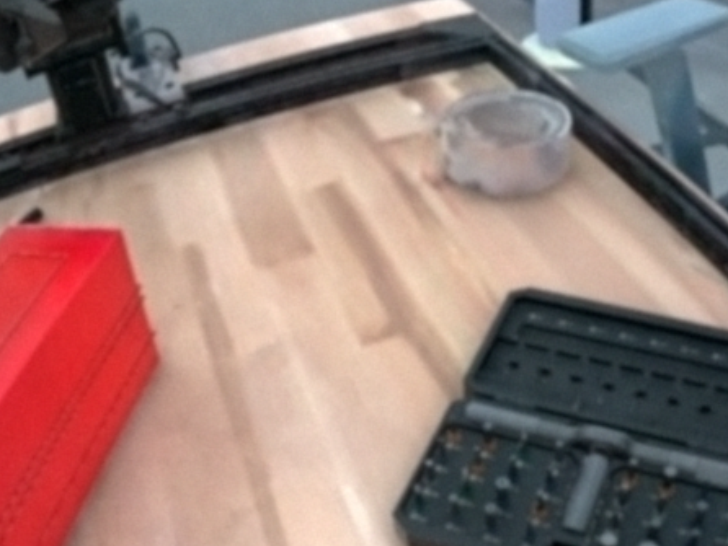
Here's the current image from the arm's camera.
Please give distance of the surface at (397, 445) from the clear round cylinder at (497, 127). (Unit: centimeters) Just the number.
=> 30.9
Is the clear round cylinder at (497, 127) more remote from the camera than the surface at (497, 468)? True or false?
=> True.
Is it the case that the surface at (549, 188) is closer to the camera than the surface at (397, 445)? True or false?
=> False.
Has the surface at (479, 211) got more than 100 centimetres of space between it and the camera? True or false?
=> False.
The surface at (100, 240) — depth (centimeters)? Just the number.
=> 43.9
What's the camera's distance to the surface at (532, 336) (centimeters)? Just the number.
=> 47.3
The surface at (549, 188) to the surface at (684, 313), how far (centimeters)? Just the number.
=> 15.8
What is the Euclidean distance between the surface at (497, 468) and the surface at (100, 240) (centimeters)? Just the number.
=> 23.5
